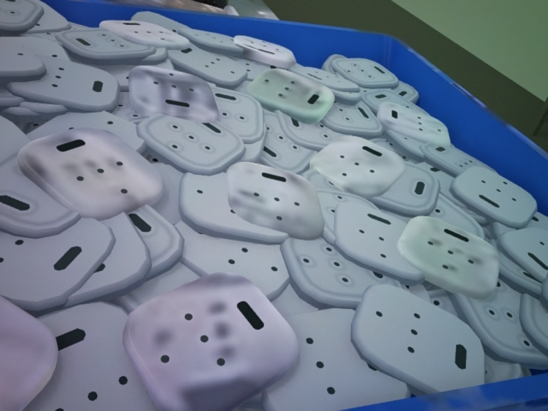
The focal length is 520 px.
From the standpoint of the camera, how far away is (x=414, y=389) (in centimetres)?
12.3

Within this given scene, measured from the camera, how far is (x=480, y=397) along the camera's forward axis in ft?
0.35

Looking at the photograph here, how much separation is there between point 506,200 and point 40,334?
175mm

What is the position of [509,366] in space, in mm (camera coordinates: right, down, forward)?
(64, 44, 142)

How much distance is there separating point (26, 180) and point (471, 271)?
0.434 ft

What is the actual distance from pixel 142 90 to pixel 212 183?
1.96 inches

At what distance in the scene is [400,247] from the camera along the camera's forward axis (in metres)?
0.16

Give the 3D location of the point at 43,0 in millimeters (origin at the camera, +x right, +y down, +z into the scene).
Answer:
(-108, -96, 242)

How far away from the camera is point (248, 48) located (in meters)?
0.25

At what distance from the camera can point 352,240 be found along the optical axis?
159 millimetres

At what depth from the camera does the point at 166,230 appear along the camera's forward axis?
0.14 m

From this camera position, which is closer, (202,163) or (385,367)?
(385,367)

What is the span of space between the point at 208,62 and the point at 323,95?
0.05 metres

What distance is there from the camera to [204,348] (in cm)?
11.6

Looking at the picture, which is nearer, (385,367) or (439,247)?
(385,367)

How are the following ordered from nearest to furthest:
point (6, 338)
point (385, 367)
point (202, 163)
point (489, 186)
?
1. point (6, 338)
2. point (385, 367)
3. point (202, 163)
4. point (489, 186)

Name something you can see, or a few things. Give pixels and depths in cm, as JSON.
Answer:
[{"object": "white plate", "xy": [458, 272], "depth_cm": 15.9}]

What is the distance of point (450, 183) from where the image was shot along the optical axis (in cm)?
21.4
